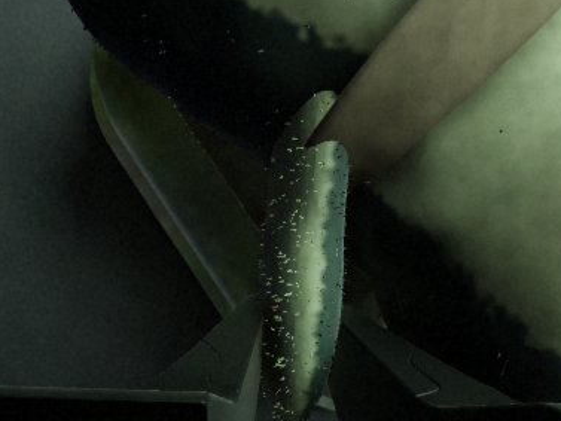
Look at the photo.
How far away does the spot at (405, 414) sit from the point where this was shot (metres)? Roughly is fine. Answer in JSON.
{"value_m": 0.06}
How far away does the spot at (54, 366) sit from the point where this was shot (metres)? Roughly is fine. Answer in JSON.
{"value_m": 0.19}
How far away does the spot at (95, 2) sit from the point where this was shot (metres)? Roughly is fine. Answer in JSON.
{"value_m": 0.08}
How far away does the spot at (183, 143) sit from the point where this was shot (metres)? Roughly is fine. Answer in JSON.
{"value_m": 0.16}
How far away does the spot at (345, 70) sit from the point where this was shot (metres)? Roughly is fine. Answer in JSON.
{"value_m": 0.07}
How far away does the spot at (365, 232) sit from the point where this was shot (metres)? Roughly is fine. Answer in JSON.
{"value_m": 0.08}
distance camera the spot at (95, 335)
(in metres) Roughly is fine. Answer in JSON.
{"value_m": 0.19}
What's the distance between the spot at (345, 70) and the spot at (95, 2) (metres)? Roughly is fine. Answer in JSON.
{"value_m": 0.06}
